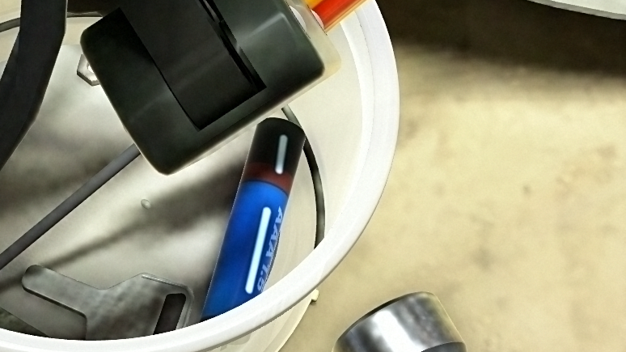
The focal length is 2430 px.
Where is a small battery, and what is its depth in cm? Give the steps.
Location: (257, 243)
Edges: (229, 217), (279, 231)
Apparent span = sqrt((279 - 229)**2 + (231 - 217)**2) = 52 px
True span ~ 1.1 cm
Distance from the camera = focal length * true span / apparent span = 2430 * 1.1 / 52 = 51.4 cm
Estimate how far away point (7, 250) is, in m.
0.482
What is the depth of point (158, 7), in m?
0.326
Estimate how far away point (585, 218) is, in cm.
50.5
